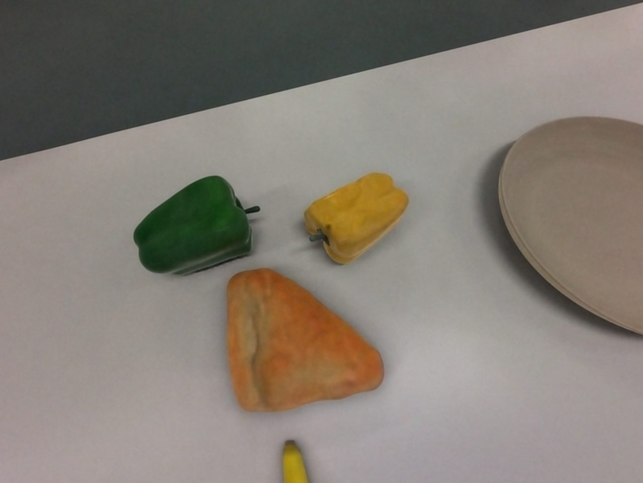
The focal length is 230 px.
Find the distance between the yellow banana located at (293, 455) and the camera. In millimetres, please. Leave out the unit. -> 164
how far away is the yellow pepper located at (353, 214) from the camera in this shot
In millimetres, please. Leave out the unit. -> 182
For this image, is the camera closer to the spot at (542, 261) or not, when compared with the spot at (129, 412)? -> No
